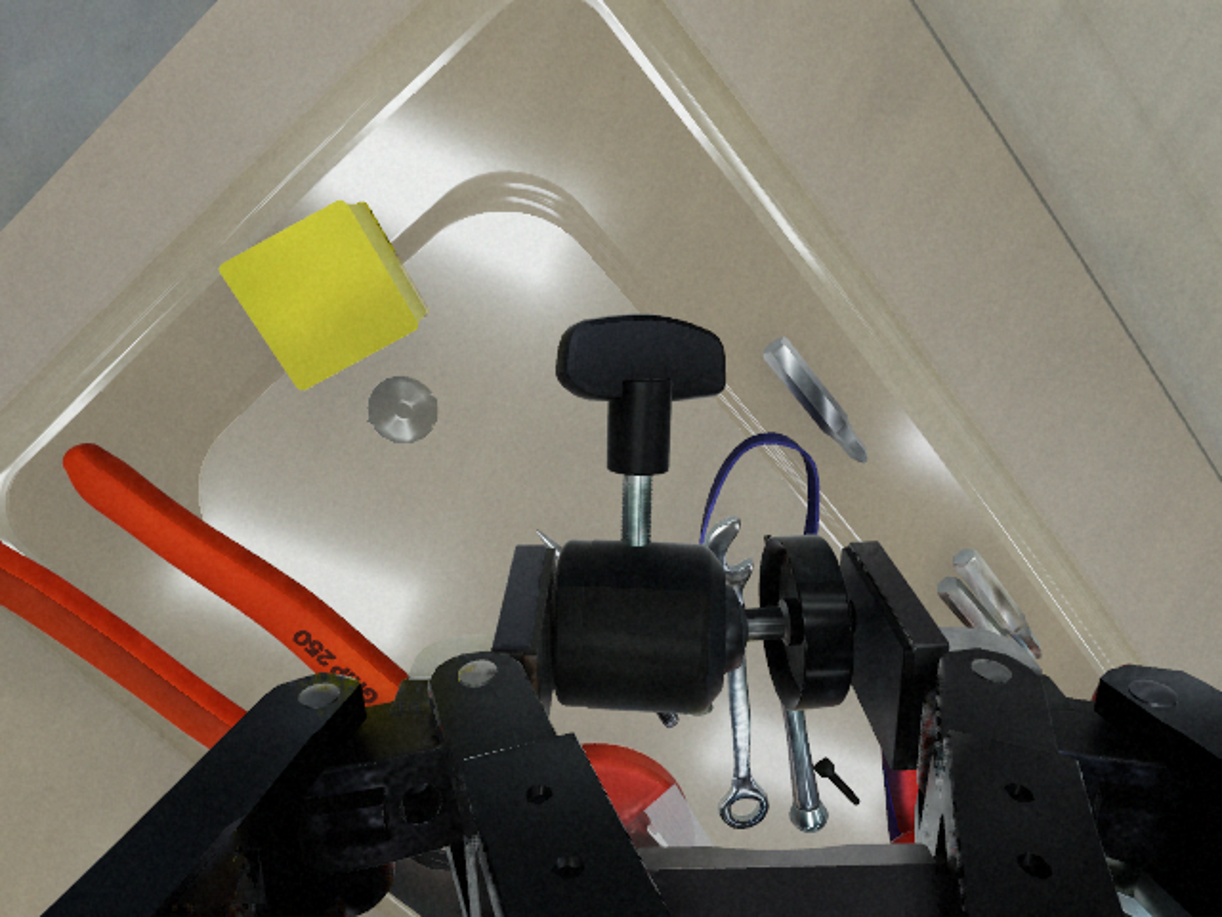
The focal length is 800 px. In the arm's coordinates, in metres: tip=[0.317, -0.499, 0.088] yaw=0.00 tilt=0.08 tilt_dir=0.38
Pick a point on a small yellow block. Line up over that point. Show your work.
Small yellow block: at (306, 272)
Going straight down, the gripper lands at: (657, 490)
Error right in the picture: about -0.075 m
Error up in the picture: about 0.056 m
Picture right, in the arm's axes = (cos(yaw), sin(yaw)) = (cos(0.00), sin(0.00)) = (1.000, 0.000)
Picture up, in the arm's axes = (-sin(yaw), cos(yaw)) = (0.000, 1.000)
Move = error right * picture right + error up * picture up = -0.075 * (1.000, 0.000) + 0.056 * (0.000, 1.000) = (-0.075, 0.056) m
Goal = tip + move = (0.317, -0.499) + (-0.075, 0.056) = (0.242, -0.443) m
Distance to move = sqrt((-0.075)^2 + 0.056^2) = 0.094 m
Lined up already (within 0.02 m)? 0.094 >= 0.02, so no
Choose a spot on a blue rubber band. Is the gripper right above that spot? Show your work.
Blue rubber band: at (812, 514)
Going straight down, the gripper lands at: (657, 490)
Error right in the picture: about 0.039 m
Error up in the picture: about -0.006 m
Picture right, in the arm's axes = (cos(yaw), sin(yaw)) = (cos(0.00), sin(0.00)) = (1.000, 0.000)
Picture up, in the arm's axes = (-sin(yaw), cos(yaw)) = (0.000, 1.000)
Move = error right * picture right + error up * picture up = 0.039 * (1.000, 0.000) + (-0.006) * (0.000, 1.000) = (0.039, -0.006) m
Goal = tip + move = (0.317, -0.499) + (0.039, -0.006) = (0.356, -0.505) m
Distance to move = sqrt(0.039^2 + (-0.006)^2) = 0.039 m
Lined up (within 0.02 m)? 0.039 >= 0.02, so no
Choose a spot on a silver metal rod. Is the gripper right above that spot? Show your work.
Silver metal rod: at (800, 814)
Going straight down, the gripper lands at: (657, 490)
Error right in the picture: about 0.041 m
Error up in the picture: about -0.095 m
Picture right, in the arm's axes = (cos(yaw), sin(yaw)) = (cos(0.00), sin(0.00)) = (1.000, 0.000)
Picture up, in the arm's axes = (-sin(yaw), cos(yaw)) = (0.000, 1.000)
Move = error right * picture right + error up * picture up = 0.041 * (1.000, 0.000) + (-0.095) * (0.000, 1.000) = (0.041, -0.095) m
Goal = tip + move = (0.317, -0.499) + (0.041, -0.095) = (0.358, -0.594) m
Distance to move = sqrt(0.041^2 + (-0.095)^2) = 0.103 m
Lined up (within 0.02 m)? 0.103 >= 0.02, so no
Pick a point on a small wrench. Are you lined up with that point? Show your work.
Small wrench: at (743, 788)
Going straight down, the gripper lands at: (657, 490)
Error right in the picture: about 0.026 m
Error up in the picture: about -0.089 m
Picture right, in the arm's axes = (cos(yaw), sin(yaw)) = (cos(0.00), sin(0.00)) = (1.000, 0.000)
Picture up, in the arm's axes = (-sin(yaw), cos(yaw)) = (0.000, 1.000)
Move = error right * picture right + error up * picture up = 0.026 * (1.000, 0.000) + (-0.089) * (0.000, 1.000) = (0.026, -0.089) m
Goal = tip + move = (0.317, -0.499) + (0.026, -0.089) = (0.343, -0.588) m
Distance to move = sqrt(0.026^2 + (-0.089)^2) = 0.093 m
Lined up (within 0.02 m)? 0.093 >= 0.02, so no
